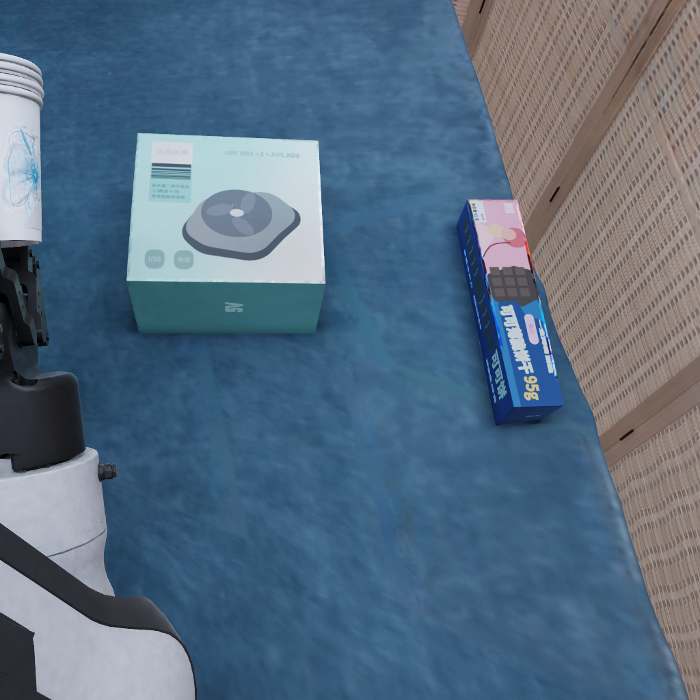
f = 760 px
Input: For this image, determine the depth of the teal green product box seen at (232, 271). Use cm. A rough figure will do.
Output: 64
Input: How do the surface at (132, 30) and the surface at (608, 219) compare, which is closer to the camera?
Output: surface at (132, 30)
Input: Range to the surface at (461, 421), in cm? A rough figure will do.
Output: 71
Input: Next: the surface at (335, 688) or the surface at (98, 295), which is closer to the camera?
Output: surface at (335, 688)
